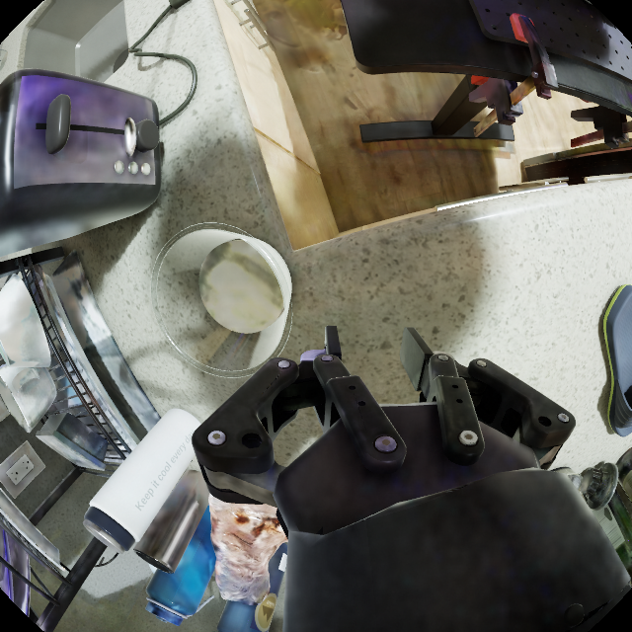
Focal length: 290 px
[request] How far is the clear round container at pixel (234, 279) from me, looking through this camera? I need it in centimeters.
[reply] Around 26.9cm.
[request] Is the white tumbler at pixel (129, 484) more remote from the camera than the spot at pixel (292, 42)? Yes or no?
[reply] no
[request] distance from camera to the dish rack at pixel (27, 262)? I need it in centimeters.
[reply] Its depth is about 25.1cm.
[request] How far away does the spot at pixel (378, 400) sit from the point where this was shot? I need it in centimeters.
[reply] That's 31.2cm.
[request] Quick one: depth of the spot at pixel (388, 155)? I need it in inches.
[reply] The depth is 37.4in.
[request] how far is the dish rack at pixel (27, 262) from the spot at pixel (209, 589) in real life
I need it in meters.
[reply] Looks like 0.758m.
